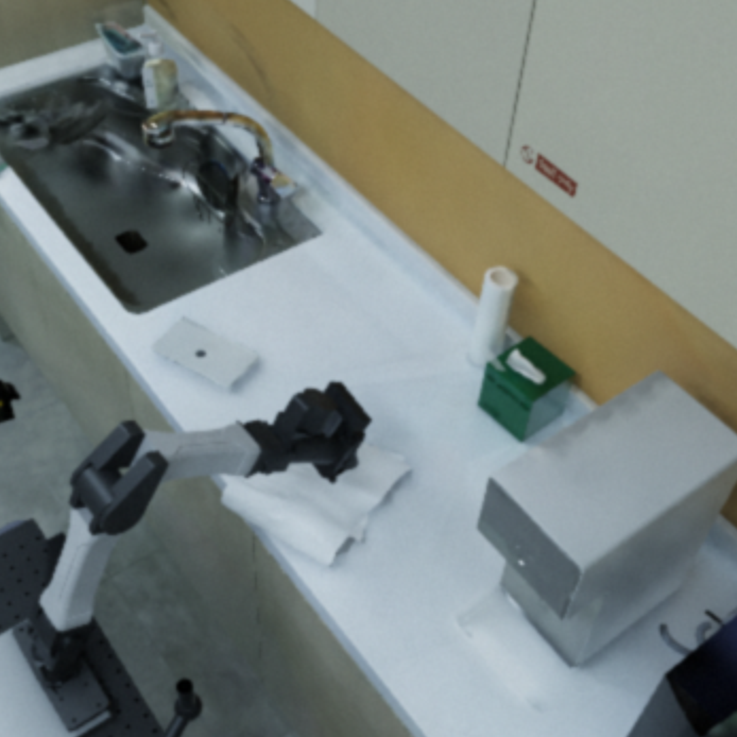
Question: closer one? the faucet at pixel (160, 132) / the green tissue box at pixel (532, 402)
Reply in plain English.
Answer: The green tissue box, by the look of it.

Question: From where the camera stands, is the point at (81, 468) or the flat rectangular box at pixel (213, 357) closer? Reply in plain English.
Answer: That's the point at (81, 468).

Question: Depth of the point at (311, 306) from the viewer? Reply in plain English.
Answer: Around 2.05 meters.

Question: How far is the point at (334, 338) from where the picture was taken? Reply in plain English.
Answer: About 2.00 meters.

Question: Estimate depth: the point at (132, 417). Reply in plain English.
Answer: It's about 2.17 meters away.

